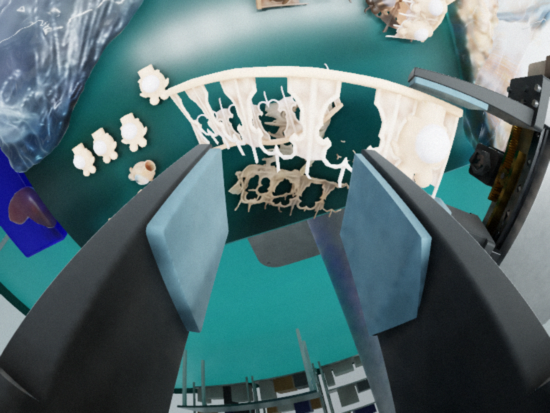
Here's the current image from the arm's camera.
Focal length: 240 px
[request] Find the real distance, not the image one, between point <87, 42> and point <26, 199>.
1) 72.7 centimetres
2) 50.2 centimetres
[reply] 1)
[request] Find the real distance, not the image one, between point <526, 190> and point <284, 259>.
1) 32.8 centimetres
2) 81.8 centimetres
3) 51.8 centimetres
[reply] 2)
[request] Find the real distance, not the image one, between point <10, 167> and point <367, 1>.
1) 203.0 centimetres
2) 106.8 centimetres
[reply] 2)
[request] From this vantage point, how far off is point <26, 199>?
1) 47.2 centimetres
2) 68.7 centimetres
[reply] 1)
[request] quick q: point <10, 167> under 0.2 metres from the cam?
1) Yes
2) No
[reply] 2)
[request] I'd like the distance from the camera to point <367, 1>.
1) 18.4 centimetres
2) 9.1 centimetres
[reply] 1)
